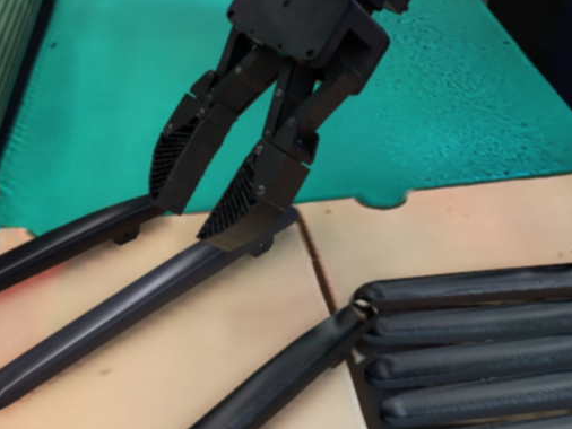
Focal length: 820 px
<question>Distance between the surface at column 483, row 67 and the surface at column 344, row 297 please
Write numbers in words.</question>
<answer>thirty-eight centimetres</answer>
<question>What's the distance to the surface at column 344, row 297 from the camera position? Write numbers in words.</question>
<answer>fifty-three centimetres</answer>
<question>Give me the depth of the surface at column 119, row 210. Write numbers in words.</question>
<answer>fifty-seven centimetres</answer>
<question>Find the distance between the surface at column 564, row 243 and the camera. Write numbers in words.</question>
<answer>fifty-seven centimetres</answer>
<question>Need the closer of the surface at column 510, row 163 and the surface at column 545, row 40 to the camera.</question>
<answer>the surface at column 510, row 163</answer>
